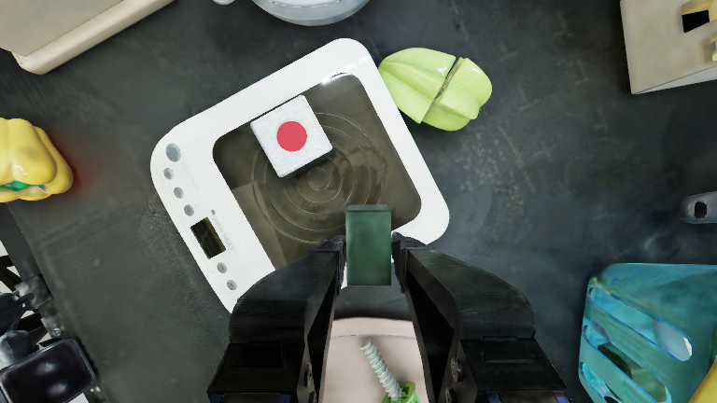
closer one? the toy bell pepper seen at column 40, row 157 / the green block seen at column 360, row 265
the green block
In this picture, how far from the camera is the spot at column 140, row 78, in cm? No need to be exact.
21 centimetres
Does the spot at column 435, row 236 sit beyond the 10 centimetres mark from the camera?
yes
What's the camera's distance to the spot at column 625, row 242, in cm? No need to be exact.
23 centimetres
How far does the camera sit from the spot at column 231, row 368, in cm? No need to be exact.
6 centimetres
